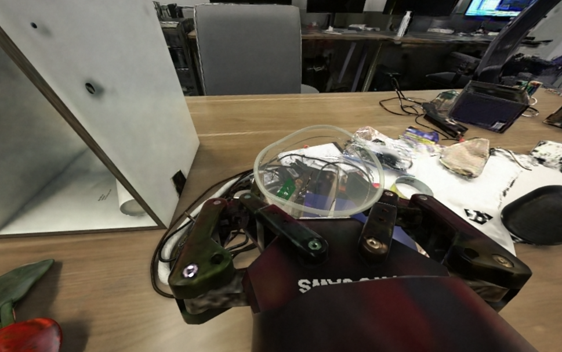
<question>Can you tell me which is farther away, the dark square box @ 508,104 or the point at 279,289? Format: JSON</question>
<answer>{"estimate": "dark square box @ 508,104"}</answer>
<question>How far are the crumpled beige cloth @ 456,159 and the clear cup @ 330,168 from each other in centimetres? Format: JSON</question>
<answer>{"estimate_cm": 54.1}</answer>
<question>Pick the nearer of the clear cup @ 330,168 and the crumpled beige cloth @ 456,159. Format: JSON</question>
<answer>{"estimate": "clear cup"}</answer>
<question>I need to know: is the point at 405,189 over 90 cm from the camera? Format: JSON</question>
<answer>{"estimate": false}</answer>
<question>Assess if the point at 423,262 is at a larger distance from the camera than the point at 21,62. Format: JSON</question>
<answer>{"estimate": false}</answer>
